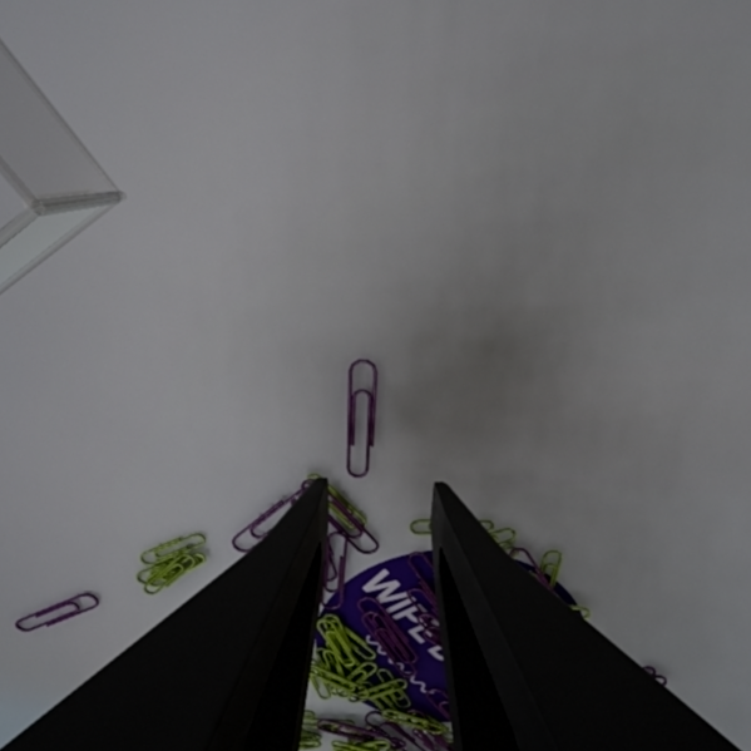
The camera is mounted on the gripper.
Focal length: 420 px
The purple clip at (370,426) is how far from the camera (cm)?
~14.9 centimetres
sideways and vertical correction to aim the gripper at the spot at pixel (352,509) (cm)?
left by 1.0 centimetres, down by 4.5 centimetres
Which way is the purple clip at (370,426) from the fingertips, left or right, and how far (cm)?
left by 0.3 centimetres
From the gripper's perspective, how far above or below its aim is the spot at pixel (367,683) (cm)?
down by 15.9 centimetres
